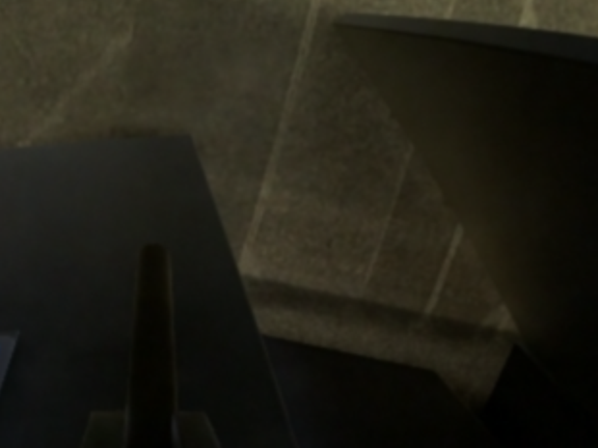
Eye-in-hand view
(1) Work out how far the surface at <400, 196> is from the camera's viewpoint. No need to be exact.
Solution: 73 centimetres.
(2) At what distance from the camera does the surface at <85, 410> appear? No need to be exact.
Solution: 20 centimetres.
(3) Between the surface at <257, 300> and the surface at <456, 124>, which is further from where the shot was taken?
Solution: The surface at <257, 300>.
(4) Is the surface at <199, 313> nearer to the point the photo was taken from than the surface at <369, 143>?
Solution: Yes.
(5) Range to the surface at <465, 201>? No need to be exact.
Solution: 64 centimetres.
